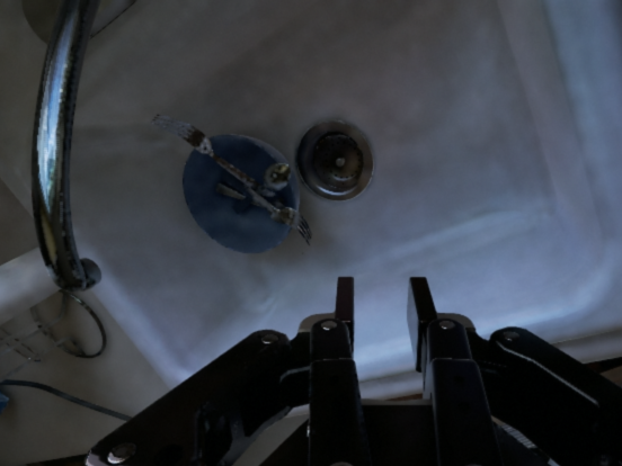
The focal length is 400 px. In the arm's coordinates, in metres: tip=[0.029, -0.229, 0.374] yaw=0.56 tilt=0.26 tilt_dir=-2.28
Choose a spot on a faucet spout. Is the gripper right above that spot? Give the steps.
Faucet spout: pixel (60, 69)
Going straight down, the gripper lands at: (440, 136)
Offset right in the image: about -0.249 m
Offset up in the image: about 0.083 m
Image right, in the arm's axes = (cos(yaw), sin(yaw)) = (cos(0.56), sin(0.56)) = (0.847, 0.531)
Image up, in the arm's axes = (-sin(yaw), cos(yaw)) = (-0.531, 0.847)
Move = offset right * image right + offset up * image up = -0.249 * (0.847, 0.531) + 0.083 * (-0.531, 0.847) = (-0.255, -0.062) m
New position = tip + move = (0.029, -0.229) + (-0.255, -0.062) = (-0.226, -0.291) m
Length of the move = sqrt((-0.255)^2 + (-0.062)^2) = 0.262 m
Lined up (within 0.02 m)? 0.262 >= 0.02, so no
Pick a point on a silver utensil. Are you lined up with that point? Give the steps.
Silver utensil: pixel (290, 214)
Going straight down, the gripper lands at: (440, 136)
Offset right in the image: about -0.188 m
Offset up in the image: about -0.099 m
Image right, in the arm's axes = (cos(yaw), sin(yaw)) = (cos(0.56), sin(0.56)) = (0.847, 0.531)
Image up, in the arm's axes = (-sin(yaw), cos(yaw)) = (-0.531, 0.847)
Move = offset right * image right + offset up * image up = -0.188 * (0.847, 0.531) + (-0.099) * (-0.531, 0.847) = (-0.107, -0.184) m
New position = tip + move = (0.029, -0.229) + (-0.107, -0.184) = (-0.078, -0.413) m
Length of the move = sqrt((-0.107)^2 + (-0.184)^2) = 0.213 m
Lined up (within 0.02 m)? 0.213 >= 0.02, so no
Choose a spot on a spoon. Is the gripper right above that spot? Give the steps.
Spoon: pixel (275, 173)
Going straight down, the gripper lands at: (440, 136)
Offset right in the image: about -0.203 m
Offset up in the image: about -0.044 m
Image right, in the arm's axes = (cos(yaw), sin(yaw)) = (cos(0.56), sin(0.56)) = (0.847, 0.531)
Image up, in the arm's axes = (-sin(yaw), cos(yaw)) = (-0.531, 0.847)
Move = offset right * image right + offset up * image up = -0.203 * (0.847, 0.531) + (-0.044) * (-0.531, 0.847) = (-0.149, -0.145) m
New position = tip + move = (0.029, -0.229) + (-0.149, -0.145) = (-0.120, -0.374) m
Length of the move = sqrt((-0.149)^2 + (-0.145)^2) = 0.208 m
Lined up (within 0.02 m)? 0.208 >= 0.02, so no
